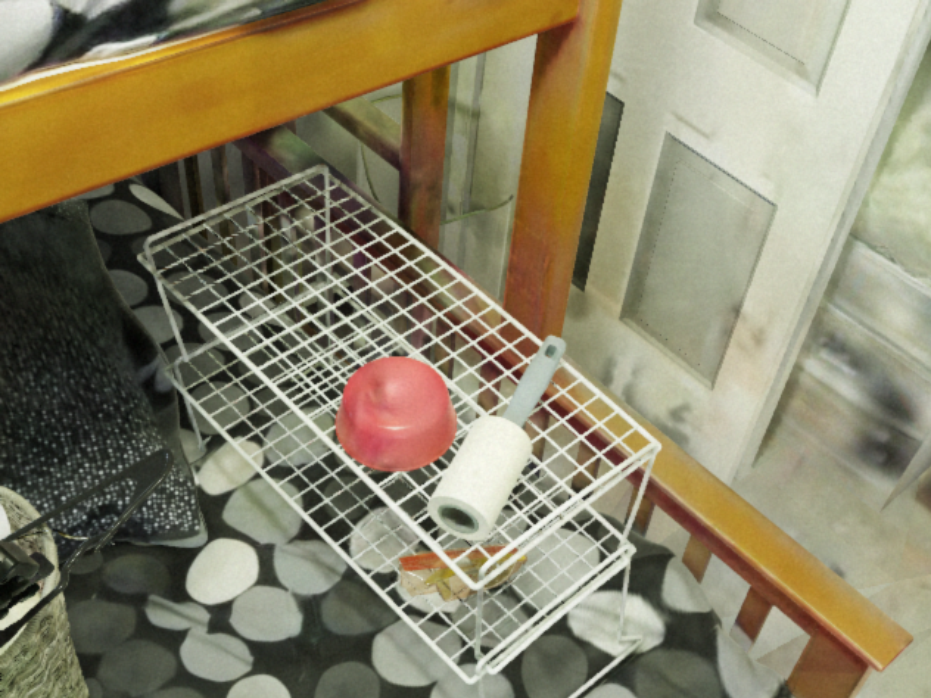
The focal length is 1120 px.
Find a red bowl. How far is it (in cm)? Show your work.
Position in the image: (388, 435)
Edges: (335, 414), (456, 414)
Size in pixels = 456 − 335 = 121 px
Actual size ≈ 11.5 cm
Depth = focal length × actual size ÷ size in pixels = 1120 × 11.5 ÷ 121 = 106.4 cm
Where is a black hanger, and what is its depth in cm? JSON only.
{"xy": [152, 477], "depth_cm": 103.3}
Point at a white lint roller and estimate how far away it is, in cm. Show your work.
Position in the image: (492, 461)
Edges: (475, 420), (531, 449)
Size in pixels = √((531 − 475)² + (449 − 420)²) = 63 px
Actual size ≈ 5.9 cm
Depth = focal length × actual size ÷ size in pixels = 1120 × 5.9 ÷ 63 = 104.9 cm
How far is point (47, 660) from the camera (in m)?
1.053
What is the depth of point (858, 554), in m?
2.542
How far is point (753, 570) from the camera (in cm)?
135.0
